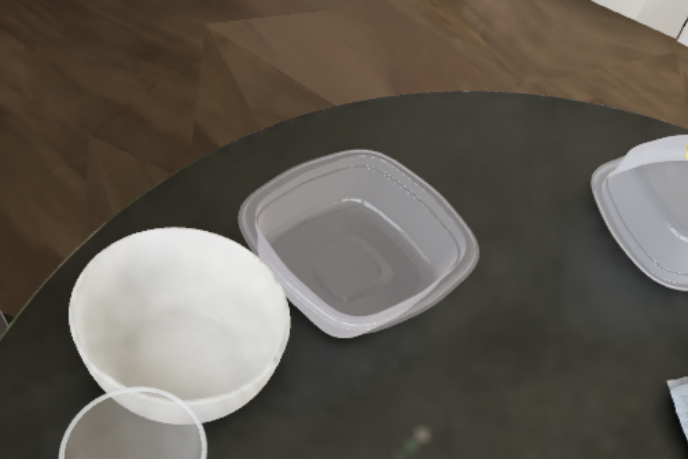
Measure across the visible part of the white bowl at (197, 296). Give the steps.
Physical size ~ 16.3 cm
Opposite edges: (74, 285), (283, 351)
Apparent size = sqrt((283 - 74)**2 + (351 - 285)**2) = 219 px
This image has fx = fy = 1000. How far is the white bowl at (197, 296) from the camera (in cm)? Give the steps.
Depth = focal length * physical size / apparent size = 1000 * 16.3 / 219 = 74.4 cm
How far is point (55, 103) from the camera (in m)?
1.915
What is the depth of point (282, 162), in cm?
96.3
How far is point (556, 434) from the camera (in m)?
0.844
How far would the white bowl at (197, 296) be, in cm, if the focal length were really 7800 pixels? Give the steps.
Depth = focal length * physical size / apparent size = 7800 * 16.3 / 219 = 580.5 cm
